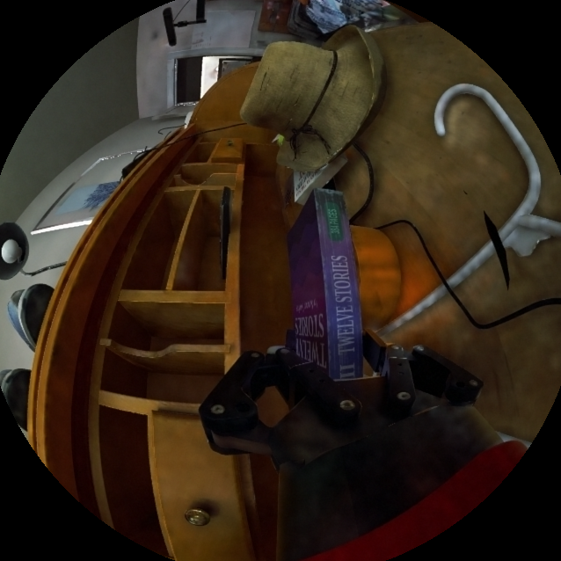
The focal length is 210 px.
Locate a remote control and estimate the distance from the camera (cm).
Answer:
(224, 229), 30.6 cm

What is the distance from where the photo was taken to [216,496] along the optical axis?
105 millimetres

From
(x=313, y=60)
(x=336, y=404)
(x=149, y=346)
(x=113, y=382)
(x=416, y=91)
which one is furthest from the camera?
(x=149, y=346)

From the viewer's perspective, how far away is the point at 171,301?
0.235 meters

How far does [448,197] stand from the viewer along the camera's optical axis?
10.6 cm

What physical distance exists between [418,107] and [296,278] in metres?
0.221

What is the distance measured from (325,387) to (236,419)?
3.8 centimetres

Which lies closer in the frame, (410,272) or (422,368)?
(422,368)

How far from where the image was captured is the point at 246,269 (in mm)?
455

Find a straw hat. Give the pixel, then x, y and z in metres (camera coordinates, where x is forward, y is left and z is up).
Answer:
[341, 81], at (0.154, -0.072, 0.233)

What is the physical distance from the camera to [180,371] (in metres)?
0.278

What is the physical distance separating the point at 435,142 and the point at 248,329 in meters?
0.382

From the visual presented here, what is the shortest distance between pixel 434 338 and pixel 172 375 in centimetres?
36.9

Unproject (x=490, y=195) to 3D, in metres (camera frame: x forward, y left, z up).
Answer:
(0.071, -0.128, 0.052)

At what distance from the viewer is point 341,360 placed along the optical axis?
14.4cm

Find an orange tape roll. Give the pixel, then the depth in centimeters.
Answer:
[375, 282], 16.0 centimeters

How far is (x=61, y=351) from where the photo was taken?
122 millimetres

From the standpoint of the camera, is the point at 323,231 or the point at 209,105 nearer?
the point at 323,231

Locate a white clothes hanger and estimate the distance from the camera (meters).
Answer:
[507, 230], 0.060 meters

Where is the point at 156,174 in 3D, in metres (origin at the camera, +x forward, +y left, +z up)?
(0.370, 0.285, 0.243)

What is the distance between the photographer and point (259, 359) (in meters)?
0.108
